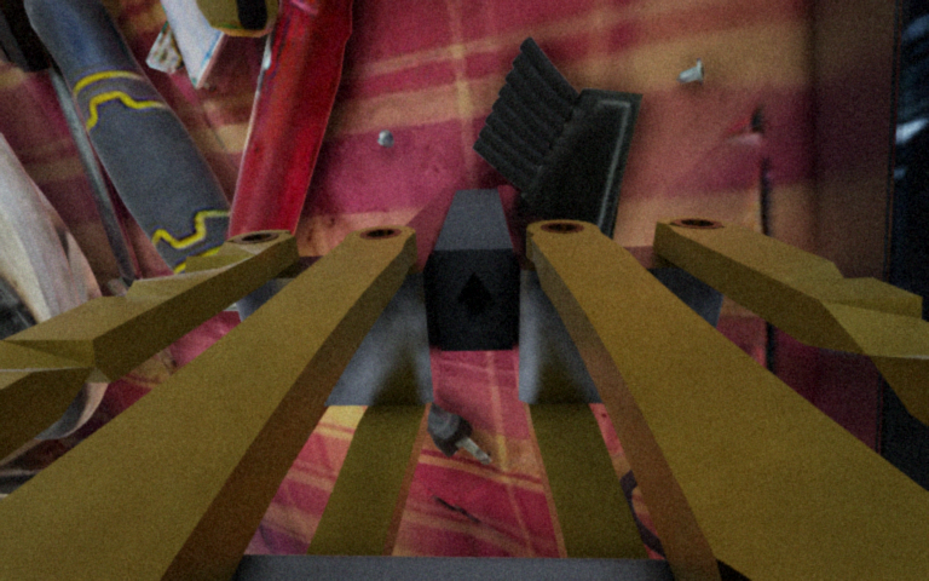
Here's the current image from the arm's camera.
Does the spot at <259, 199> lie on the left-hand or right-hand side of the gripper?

Left

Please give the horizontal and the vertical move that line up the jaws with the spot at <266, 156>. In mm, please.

71 mm to the left / 20 mm up

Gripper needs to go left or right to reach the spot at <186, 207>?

Left

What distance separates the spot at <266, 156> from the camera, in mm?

131 mm

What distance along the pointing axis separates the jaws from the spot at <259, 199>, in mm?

10 mm

